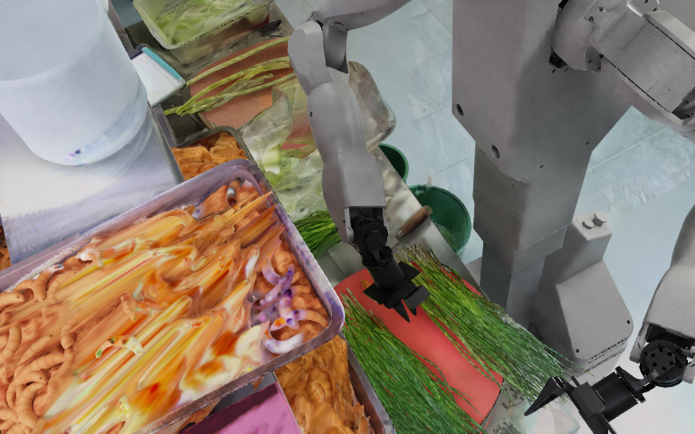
Is the green onion handful near (471, 312) nearer to the point the photo was taken from than the spot at pixel (326, 375)? Write 1 for yes and 0 for no.
Answer:
0
Is the spot at pixel (230, 202) nearer to the point the photo was taken from than the spot at pixel (384, 396)? Write 1 for yes and 0 for no.
Answer:
1
Is the spot at pixel (538, 223) nearer to the point the photo was taken from than the spot at pixel (557, 378)? Write 1 for yes and 0 for no.
Answer:
0
camera to the spot at pixel (13, 13) distance pls
Answer in cm. Round it. Digits only.
Answer:
106
Can you tell if the spot at pixel (345, 178) is more than 60cm away from the camera? Write 1 for yes and 0 for no.
Answer:
1
